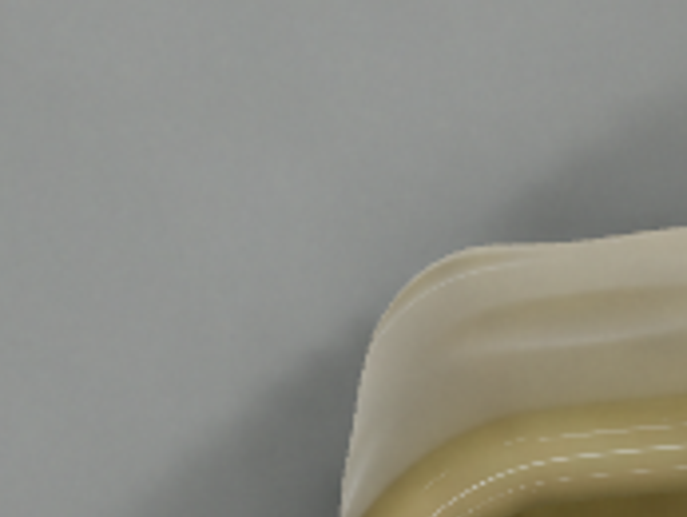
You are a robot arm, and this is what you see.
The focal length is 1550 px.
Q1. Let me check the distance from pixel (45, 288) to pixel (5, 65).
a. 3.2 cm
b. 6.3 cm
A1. a

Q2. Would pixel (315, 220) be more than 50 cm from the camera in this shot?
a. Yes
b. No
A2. b

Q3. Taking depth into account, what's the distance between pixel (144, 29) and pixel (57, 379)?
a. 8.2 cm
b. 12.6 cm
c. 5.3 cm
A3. c

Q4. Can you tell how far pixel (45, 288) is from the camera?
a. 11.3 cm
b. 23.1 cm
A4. b

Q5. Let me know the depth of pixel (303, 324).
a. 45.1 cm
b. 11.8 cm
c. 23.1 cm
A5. c

